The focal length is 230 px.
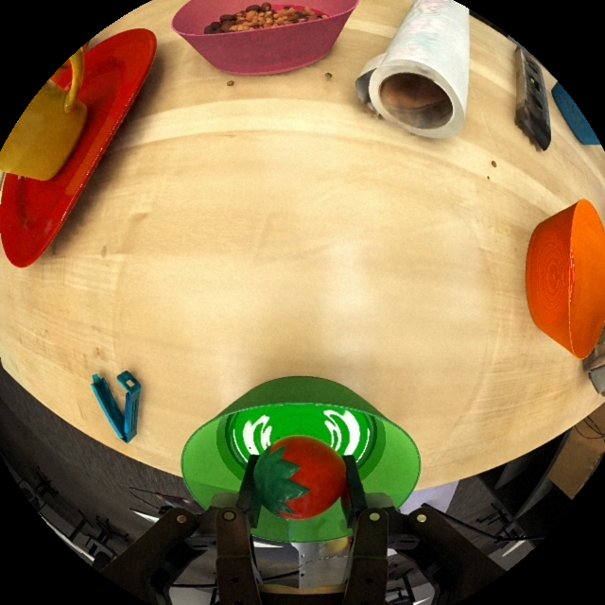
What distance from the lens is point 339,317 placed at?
0.122 m

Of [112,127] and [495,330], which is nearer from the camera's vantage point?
[112,127]

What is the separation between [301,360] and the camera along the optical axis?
4.93 inches

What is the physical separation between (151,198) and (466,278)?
0.201 meters

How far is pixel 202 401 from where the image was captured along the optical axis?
12.9 cm

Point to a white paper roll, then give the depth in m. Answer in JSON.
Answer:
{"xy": [428, 103], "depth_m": 0.094}

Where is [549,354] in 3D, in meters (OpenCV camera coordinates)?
(0.236, 0.050, 0.128)

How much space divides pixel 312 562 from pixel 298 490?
1.036ft

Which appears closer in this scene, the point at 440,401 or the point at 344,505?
the point at 344,505

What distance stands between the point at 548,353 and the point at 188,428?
0.315 meters

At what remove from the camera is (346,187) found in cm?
11.3

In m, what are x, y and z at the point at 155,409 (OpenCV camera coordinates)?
(-0.105, 0.077, 0.131)

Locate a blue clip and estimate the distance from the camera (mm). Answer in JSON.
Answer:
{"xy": [121, 428], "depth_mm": 127}

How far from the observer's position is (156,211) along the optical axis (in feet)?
0.374

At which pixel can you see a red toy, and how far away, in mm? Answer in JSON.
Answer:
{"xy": [290, 487], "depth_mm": 72}

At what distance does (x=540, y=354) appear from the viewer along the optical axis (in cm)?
12.7

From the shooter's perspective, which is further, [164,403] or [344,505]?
[164,403]

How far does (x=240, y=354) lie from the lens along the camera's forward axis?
0.410ft

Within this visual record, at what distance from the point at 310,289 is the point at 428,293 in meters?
0.068

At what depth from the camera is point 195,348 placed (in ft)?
0.409

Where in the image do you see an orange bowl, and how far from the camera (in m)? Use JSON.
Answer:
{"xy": [562, 281], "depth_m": 0.076}
